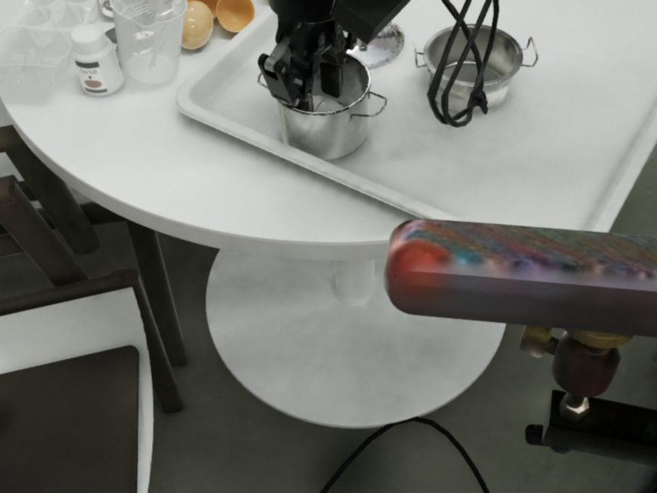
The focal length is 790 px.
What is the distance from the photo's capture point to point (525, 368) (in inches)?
57.63

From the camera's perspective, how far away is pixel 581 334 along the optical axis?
1.042 ft

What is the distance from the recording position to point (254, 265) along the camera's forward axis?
162.0cm

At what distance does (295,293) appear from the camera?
157.0 centimetres

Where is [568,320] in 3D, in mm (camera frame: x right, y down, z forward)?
(93, 29, 307)

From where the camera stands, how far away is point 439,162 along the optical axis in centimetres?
78.5

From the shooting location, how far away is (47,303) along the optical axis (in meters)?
1.101

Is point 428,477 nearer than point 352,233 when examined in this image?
No

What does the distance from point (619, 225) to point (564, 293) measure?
4.783ft

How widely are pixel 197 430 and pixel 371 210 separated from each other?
0.801 meters

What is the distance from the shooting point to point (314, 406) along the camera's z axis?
1.421m

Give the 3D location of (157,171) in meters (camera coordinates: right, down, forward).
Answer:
(-0.174, -0.076, 0.801)

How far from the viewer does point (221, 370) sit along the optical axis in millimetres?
1489

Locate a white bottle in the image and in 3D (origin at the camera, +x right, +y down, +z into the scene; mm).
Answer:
(98,68), at (-247, -191, 845)

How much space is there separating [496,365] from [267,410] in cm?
42.9

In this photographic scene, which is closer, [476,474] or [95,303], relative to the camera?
[95,303]

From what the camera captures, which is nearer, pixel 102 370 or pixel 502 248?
pixel 502 248

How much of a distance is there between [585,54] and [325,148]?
324mm
